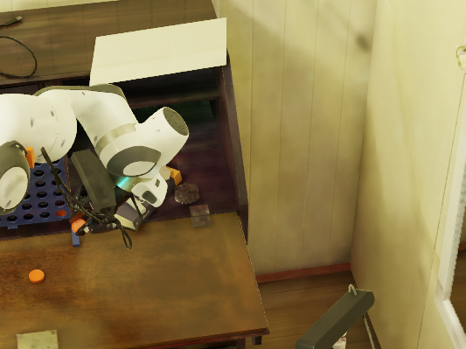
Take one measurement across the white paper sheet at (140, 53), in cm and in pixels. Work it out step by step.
Physical size ≈ 30.7 cm
Opposite edges: (92, 61), (226, 41)
Apparent size = √((226 − 92)² + (61 − 41)²) = 135 px
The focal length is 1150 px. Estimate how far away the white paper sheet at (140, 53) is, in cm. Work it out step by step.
Distance from the camera = focal length × physical size ÷ apparent size = 1150 × 30.7 ÷ 135 = 261.5 cm
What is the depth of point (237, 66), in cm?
295.7
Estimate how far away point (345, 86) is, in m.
3.060
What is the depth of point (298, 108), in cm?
308.4
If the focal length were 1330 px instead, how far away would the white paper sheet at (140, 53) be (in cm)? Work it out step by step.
Distance from the camera = focal length × physical size ÷ apparent size = 1330 × 30.7 ÷ 135 = 302.5 cm
